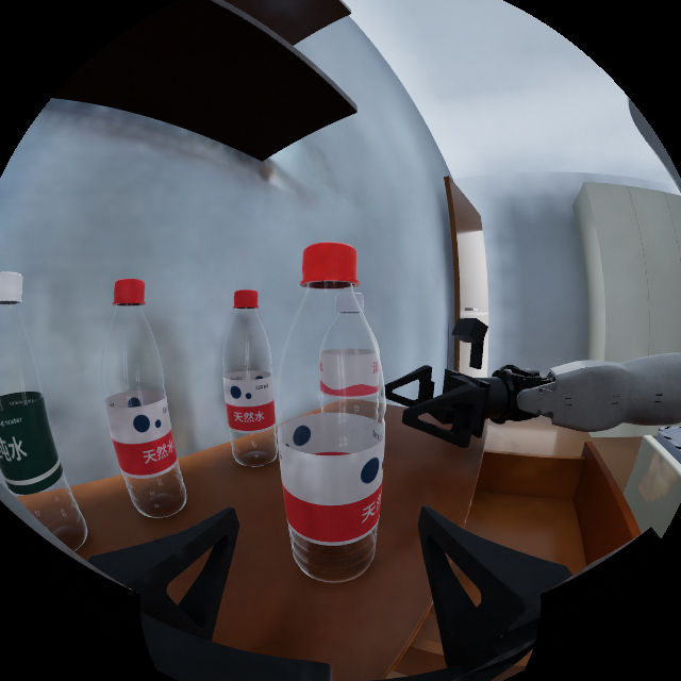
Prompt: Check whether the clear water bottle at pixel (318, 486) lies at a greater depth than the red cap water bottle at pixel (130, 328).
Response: no

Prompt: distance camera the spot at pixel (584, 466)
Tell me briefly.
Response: Approximately 0.274 m.

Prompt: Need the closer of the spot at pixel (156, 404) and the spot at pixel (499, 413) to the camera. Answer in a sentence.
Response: The spot at pixel (156, 404) is the nearer one.

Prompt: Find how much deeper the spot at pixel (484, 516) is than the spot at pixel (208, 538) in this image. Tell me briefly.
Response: By about 0.252 m.

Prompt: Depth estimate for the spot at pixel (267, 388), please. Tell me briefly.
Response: Somewhere near 0.300 m.

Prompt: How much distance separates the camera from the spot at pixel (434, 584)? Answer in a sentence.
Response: It's about 0.068 m away.

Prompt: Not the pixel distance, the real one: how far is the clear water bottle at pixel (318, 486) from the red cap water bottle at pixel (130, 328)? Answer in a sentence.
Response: I get 0.187 m.

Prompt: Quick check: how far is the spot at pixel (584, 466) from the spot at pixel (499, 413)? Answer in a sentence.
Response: I get 0.259 m.

